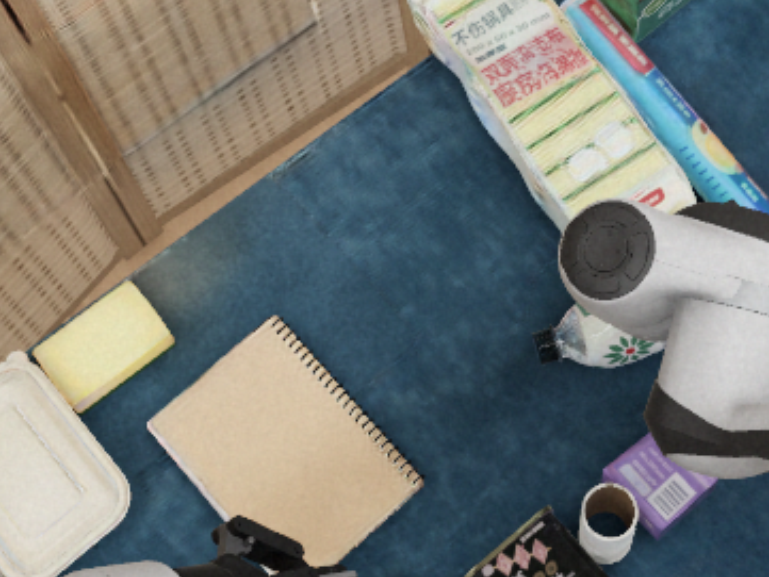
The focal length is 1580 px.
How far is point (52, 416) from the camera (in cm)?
136.4
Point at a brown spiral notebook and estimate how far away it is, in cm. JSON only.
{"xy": [282, 407], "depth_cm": 139.7}
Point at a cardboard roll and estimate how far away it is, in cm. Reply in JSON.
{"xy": [606, 548], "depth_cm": 127.7}
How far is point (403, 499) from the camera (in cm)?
136.2
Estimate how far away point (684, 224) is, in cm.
107.8
